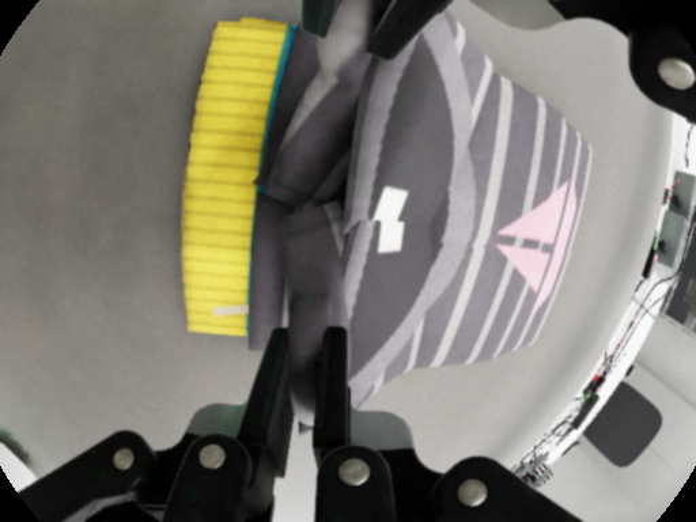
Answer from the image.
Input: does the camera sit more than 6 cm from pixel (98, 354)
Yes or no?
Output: yes
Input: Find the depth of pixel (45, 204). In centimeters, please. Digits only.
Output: 9.1
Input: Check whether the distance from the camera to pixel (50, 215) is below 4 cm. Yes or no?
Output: no
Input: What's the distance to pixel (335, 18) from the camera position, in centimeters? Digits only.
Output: 3.9
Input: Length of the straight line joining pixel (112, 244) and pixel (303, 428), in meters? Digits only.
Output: 0.135
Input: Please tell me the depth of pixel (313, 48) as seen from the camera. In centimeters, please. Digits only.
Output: 8.6
